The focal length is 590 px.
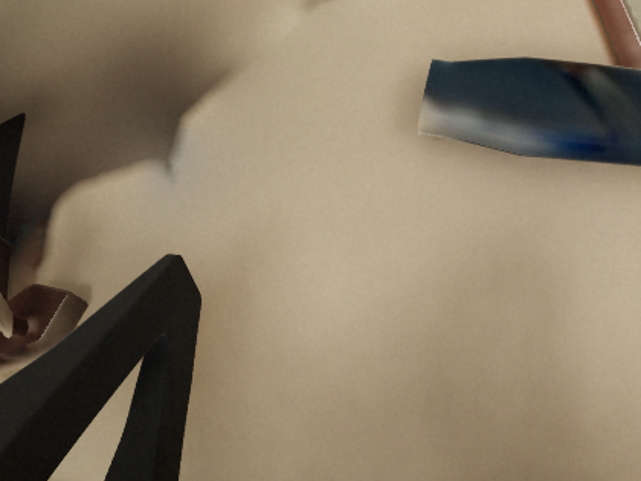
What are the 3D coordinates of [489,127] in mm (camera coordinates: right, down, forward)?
(40, -27, 136)

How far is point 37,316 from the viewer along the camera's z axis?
0.506ft

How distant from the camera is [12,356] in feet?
0.51

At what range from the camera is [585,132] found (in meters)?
0.13

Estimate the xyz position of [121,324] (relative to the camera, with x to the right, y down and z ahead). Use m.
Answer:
(-0.032, 0.014, 0.092)

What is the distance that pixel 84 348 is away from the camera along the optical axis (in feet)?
0.28

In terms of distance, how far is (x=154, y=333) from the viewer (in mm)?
102

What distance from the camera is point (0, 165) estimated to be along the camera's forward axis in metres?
0.18

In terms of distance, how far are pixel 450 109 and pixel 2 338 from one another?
14.1 centimetres

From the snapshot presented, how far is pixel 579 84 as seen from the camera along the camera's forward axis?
13.2 centimetres

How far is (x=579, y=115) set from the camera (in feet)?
0.43

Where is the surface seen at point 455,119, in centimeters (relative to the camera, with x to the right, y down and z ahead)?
(3.3, -2.9, 13.9)

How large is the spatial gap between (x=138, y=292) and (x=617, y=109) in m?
0.12

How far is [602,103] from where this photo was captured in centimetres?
13.0
